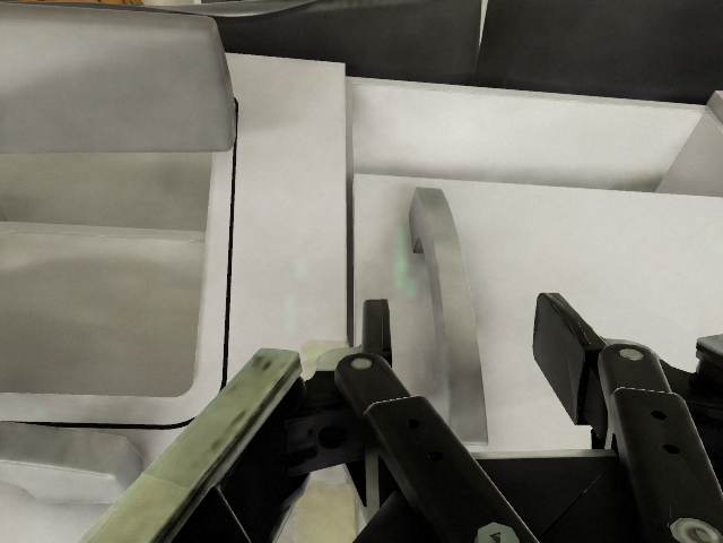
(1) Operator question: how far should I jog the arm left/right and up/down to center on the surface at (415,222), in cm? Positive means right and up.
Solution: -0.6, +0.9
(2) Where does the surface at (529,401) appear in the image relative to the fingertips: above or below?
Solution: below
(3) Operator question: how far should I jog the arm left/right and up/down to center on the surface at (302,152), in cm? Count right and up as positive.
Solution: -5.9, +3.2
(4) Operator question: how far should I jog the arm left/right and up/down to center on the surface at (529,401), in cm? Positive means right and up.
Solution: +3.0, -3.9
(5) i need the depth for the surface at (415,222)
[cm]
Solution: 24.5
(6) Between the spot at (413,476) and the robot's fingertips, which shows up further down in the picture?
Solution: the spot at (413,476)
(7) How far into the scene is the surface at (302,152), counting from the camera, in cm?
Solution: 28.6
